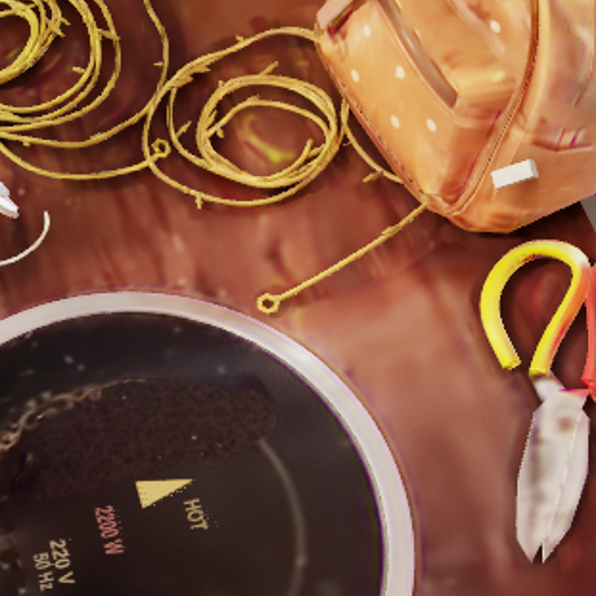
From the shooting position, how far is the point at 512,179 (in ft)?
3.24

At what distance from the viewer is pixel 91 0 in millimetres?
1137

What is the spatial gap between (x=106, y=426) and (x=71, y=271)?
106mm

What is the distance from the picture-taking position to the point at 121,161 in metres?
1.08

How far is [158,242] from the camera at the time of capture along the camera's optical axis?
105.0cm

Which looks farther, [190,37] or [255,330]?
[190,37]

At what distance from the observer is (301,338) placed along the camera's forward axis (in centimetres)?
102.5

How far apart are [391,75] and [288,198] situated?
10.4 centimetres

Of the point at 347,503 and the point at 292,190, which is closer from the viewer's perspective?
the point at 347,503

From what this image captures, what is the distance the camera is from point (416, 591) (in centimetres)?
95.3

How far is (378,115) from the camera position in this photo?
1.05m

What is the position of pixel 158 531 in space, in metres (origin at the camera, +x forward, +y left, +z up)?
(0.958, 0.077, -0.130)

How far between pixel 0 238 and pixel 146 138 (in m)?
0.11

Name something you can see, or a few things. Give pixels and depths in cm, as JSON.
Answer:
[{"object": "large yellow wire coil", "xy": [96, 50], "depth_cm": 110.7}]

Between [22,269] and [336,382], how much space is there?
0.20 m

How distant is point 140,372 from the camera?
1.00m

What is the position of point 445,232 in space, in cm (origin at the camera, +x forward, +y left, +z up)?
(106.8, -8.9, 4.0)
